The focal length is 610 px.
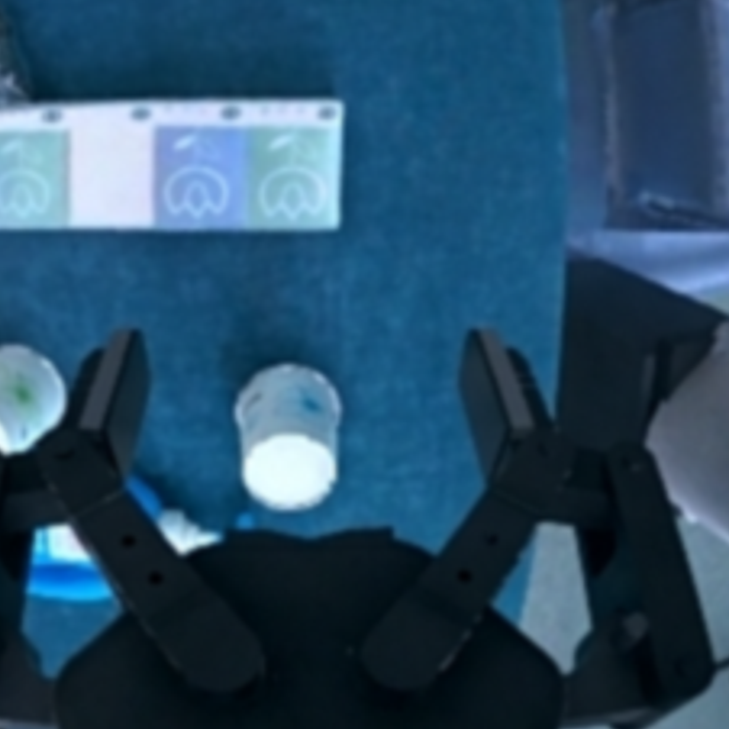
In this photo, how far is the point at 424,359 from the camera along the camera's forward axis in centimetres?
42.6

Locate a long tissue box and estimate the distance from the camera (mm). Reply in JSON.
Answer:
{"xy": [133, 153], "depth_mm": 306}

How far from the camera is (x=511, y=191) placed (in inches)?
15.35

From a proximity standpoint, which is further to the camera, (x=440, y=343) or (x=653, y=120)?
(x=653, y=120)

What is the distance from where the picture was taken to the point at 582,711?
91mm

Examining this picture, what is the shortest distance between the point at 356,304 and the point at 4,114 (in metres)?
0.254

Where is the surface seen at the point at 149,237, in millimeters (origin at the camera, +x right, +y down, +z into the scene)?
(-139, -79, 369)

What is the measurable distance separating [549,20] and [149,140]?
275 mm

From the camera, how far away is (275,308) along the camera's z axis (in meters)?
0.398

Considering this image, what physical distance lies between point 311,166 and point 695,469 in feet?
1.159

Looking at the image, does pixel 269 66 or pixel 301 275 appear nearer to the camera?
pixel 269 66

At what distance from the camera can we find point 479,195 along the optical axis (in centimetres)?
38.8

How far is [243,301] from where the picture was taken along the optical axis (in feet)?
1.290

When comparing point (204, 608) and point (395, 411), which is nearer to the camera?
point (204, 608)

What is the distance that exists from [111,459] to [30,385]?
28.5 cm

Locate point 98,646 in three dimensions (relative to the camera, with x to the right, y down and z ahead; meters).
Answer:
(-0.041, 0.049, 0.088)

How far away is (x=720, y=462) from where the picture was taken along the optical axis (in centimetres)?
38.9

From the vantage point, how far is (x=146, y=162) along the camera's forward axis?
309mm
